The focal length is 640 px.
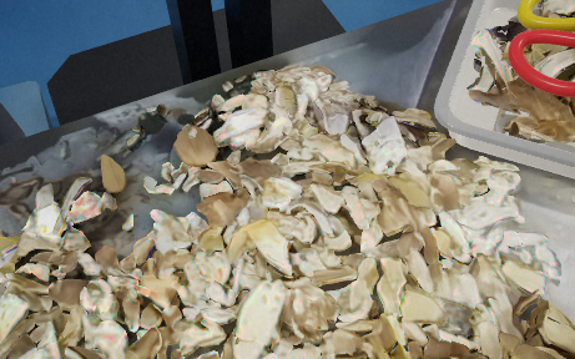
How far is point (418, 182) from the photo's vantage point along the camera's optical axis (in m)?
0.415

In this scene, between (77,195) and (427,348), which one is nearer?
(427,348)

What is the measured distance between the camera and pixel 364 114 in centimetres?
45.5

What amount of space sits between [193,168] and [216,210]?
0.143ft

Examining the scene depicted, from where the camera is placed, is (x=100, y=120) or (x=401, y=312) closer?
(x=401, y=312)

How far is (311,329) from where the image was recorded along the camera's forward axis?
353mm

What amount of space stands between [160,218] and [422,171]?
17.4cm

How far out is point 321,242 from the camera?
397mm

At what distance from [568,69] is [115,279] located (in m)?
0.326

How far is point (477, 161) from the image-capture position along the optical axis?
1.425 feet

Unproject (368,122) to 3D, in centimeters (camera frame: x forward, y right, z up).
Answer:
(44.9, 5.7, 4.0)

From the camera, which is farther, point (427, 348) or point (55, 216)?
point (55, 216)

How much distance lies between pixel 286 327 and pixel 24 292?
6.07 inches

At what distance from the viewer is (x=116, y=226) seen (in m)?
0.415

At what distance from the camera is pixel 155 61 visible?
128.9 centimetres

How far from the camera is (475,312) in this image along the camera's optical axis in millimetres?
365

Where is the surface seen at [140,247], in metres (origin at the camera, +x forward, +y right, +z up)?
(0.397, -0.092, -0.042)
